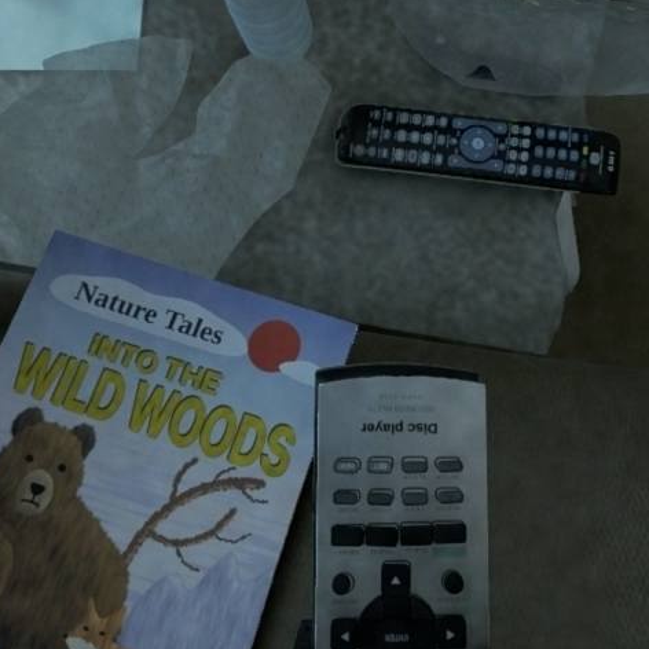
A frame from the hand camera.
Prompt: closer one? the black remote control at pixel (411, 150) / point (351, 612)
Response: Point (351, 612), I think.

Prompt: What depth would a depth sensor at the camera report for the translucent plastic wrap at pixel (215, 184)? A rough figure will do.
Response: 38 centimeters.

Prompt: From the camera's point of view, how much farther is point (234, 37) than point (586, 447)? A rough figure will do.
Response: Around 16 centimeters, I think.

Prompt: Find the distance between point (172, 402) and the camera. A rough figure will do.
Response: 24 centimeters from the camera.

